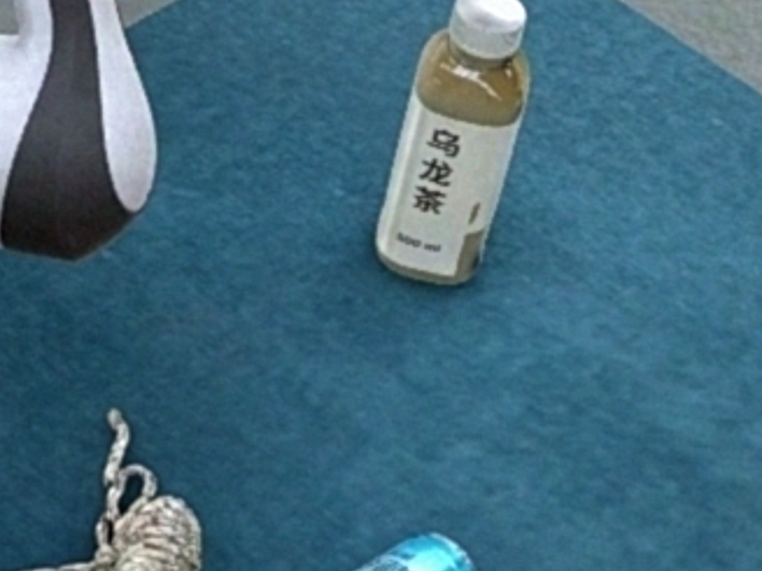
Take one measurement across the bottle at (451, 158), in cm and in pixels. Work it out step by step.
Actual size ~ 6.3 cm
Edge pixels: (399, 145), (505, 172)
Size in pixels = sqrt((505 - 399)**2 + (172 - 145)**2) = 109 px
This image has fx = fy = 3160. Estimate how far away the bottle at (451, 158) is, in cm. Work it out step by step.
Distance from the camera = focal length * actual size / size in pixels = 3160 * 6.3 / 109 = 182.6 cm
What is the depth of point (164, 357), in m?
1.791
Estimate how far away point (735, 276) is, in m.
1.923
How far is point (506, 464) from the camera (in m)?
1.784
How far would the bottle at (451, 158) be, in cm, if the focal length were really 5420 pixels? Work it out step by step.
Distance from the camera = focal length * actual size / size in pixels = 5420 * 6.3 / 109 = 313.3 cm
